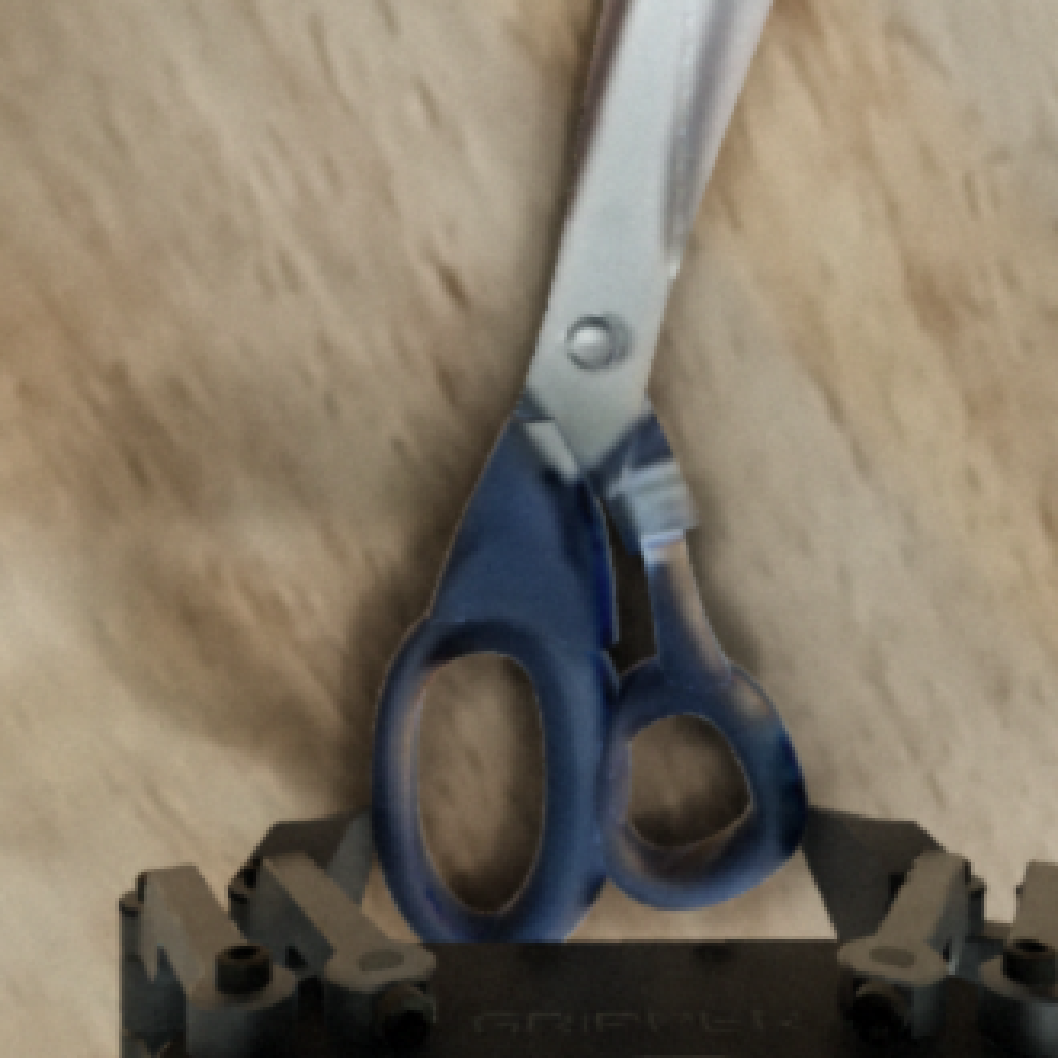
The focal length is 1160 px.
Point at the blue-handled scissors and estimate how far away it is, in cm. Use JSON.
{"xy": [549, 553], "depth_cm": 19.4}
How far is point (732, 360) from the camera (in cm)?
20.0
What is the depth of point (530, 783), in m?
0.223
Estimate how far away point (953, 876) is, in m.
0.143
